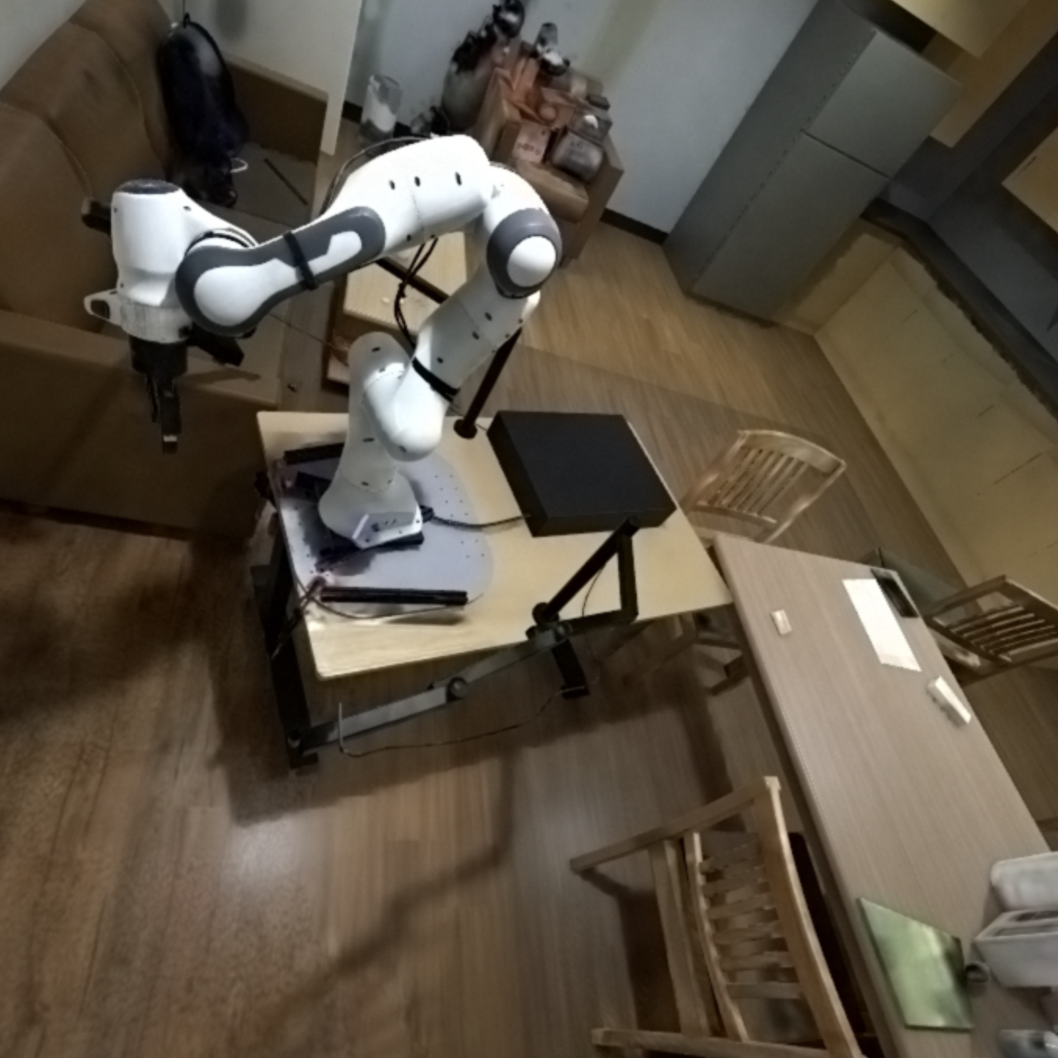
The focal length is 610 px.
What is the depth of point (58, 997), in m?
1.303
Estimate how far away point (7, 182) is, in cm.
142.7
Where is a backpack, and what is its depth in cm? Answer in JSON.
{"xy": [201, 125], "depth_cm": 221.2}
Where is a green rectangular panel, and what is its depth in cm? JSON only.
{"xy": [924, 1000], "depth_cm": 116.9}
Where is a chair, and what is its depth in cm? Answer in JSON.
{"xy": [773, 994], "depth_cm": 114.4}
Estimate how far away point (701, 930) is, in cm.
134.4
